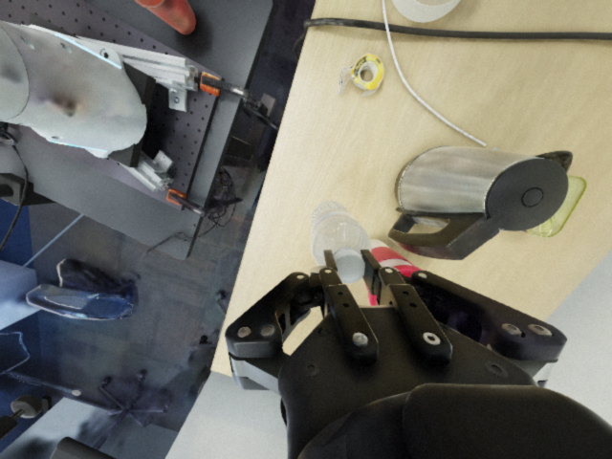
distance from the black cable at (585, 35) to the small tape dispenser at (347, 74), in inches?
14.6 inches

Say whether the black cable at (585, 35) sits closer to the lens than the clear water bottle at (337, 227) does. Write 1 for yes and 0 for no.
0

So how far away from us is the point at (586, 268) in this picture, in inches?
16.1 inches

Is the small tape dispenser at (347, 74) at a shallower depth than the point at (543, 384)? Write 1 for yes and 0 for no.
0

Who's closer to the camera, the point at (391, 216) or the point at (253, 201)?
the point at (391, 216)

